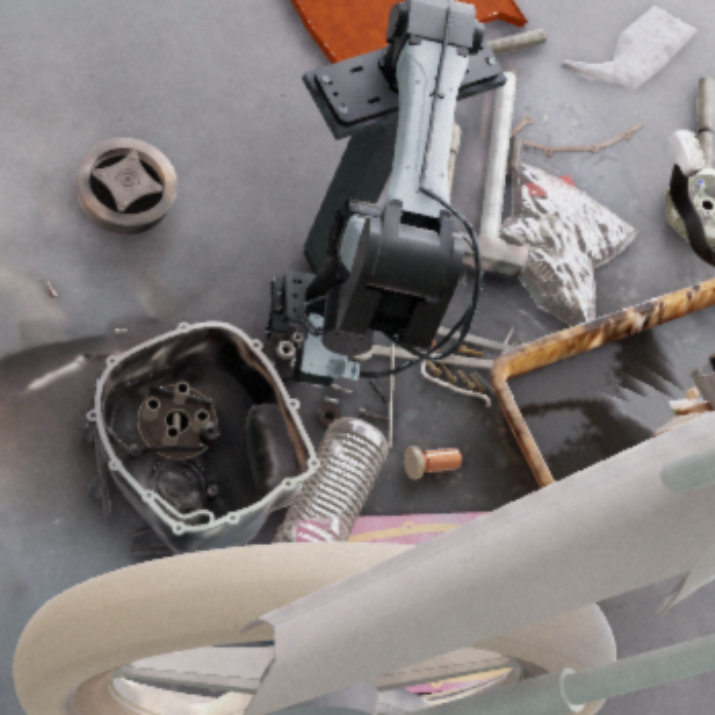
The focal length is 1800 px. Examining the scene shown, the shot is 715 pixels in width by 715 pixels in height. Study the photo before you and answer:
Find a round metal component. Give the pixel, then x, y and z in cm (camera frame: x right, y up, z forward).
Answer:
(128, 177), at (-28.2, 22.1, 220.8)

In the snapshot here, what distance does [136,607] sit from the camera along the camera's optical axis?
4.920ft

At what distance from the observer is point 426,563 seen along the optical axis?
4.646ft

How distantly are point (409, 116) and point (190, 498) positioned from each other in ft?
1.937

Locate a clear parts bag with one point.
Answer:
(584, 239)

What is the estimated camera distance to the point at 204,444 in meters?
2.110

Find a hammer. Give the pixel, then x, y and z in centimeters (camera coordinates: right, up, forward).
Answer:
[498, 161], at (18.5, 25.8, 236.6)

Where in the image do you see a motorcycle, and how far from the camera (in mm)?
[514,600], 1459 mm

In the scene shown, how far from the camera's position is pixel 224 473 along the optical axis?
2107mm

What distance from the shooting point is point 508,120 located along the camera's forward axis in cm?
240.1

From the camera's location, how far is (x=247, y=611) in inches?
57.73

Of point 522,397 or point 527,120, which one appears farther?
point 527,120

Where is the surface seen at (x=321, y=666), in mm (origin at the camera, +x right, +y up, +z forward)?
(-28, -237, 1373)

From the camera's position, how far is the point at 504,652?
1.545 meters

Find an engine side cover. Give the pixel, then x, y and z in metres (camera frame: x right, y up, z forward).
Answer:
(249,485), at (-0.127, -0.151, 2.108)

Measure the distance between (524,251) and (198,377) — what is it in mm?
465

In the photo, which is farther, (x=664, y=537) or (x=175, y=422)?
(x=175, y=422)

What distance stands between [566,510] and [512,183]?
0.974 meters

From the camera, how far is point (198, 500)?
2.085m

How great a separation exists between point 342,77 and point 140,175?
1.409 ft

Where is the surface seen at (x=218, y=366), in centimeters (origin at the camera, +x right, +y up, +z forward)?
(-16.7, -1.1, 215.9)

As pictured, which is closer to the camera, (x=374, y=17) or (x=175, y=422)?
(x=175, y=422)
